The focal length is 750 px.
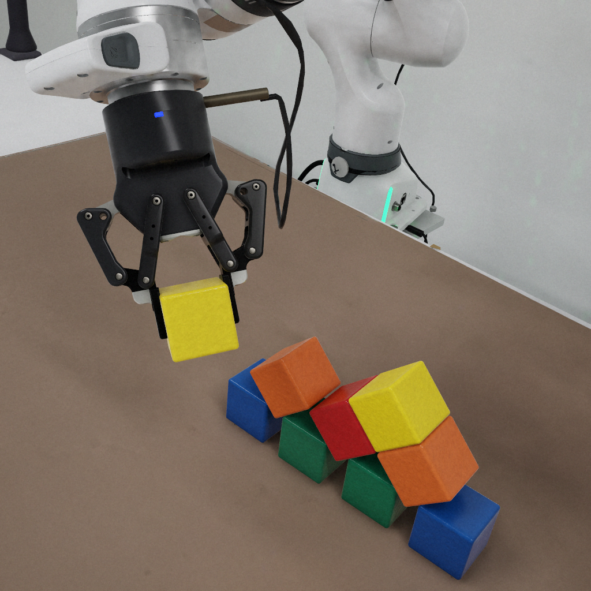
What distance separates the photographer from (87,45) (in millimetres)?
460

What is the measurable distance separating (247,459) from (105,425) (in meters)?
0.136

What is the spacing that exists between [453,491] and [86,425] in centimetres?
33.6

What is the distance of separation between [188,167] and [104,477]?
0.279 m

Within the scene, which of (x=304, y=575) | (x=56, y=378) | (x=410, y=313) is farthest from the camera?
(x=410, y=313)

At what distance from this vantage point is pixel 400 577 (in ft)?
1.919

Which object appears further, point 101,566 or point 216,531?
point 216,531

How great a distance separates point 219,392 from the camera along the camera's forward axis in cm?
74.3

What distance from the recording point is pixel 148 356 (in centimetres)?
77.9

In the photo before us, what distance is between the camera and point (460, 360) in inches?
32.61

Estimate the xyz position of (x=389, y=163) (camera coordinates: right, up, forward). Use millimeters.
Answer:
(154, 215, 1219)

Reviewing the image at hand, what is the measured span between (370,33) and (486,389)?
1.905 feet

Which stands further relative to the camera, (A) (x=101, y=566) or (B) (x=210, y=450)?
(B) (x=210, y=450)

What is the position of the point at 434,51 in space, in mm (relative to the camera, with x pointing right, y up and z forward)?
(200, 353, 1079)

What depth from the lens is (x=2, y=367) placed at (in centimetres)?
74.2

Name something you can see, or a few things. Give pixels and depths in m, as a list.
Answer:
- orange block [292,376]: 0.628 m
- blue block [461,534]: 0.565 m
- red block [329,416]: 0.611 m
- yellow block [187,316]: 0.532 m

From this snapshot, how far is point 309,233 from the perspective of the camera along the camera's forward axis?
1.038m

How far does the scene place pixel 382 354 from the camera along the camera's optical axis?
823 mm
